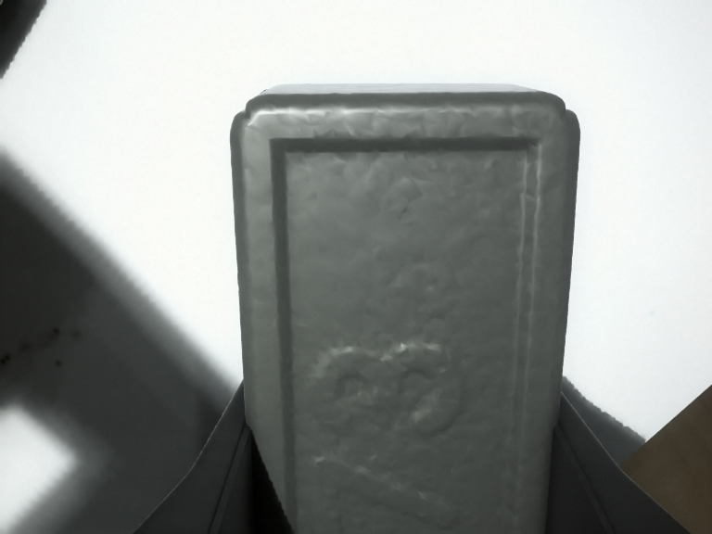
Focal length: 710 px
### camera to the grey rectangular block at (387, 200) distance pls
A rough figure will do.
approximately 10cm

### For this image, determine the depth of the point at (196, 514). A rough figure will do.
approximately 9cm

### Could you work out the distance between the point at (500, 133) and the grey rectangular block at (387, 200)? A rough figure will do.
approximately 2cm

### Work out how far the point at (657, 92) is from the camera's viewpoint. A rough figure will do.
approximately 14cm

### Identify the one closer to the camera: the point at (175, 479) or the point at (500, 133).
the point at (500, 133)

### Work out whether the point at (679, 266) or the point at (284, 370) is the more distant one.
the point at (679, 266)

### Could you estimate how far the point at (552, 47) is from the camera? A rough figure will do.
approximately 14cm

